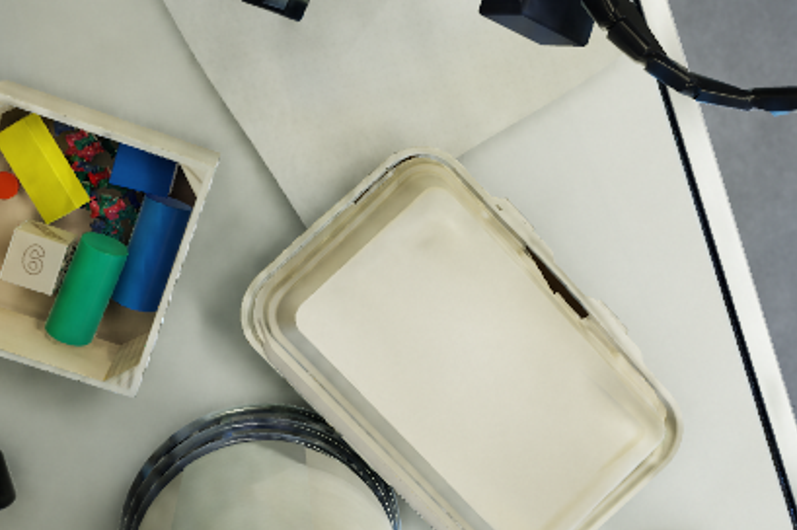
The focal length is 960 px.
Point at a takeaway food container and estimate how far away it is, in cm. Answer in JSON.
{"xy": [490, 443], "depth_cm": 51.0}
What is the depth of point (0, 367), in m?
0.56
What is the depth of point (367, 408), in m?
0.51
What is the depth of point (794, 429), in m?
0.66
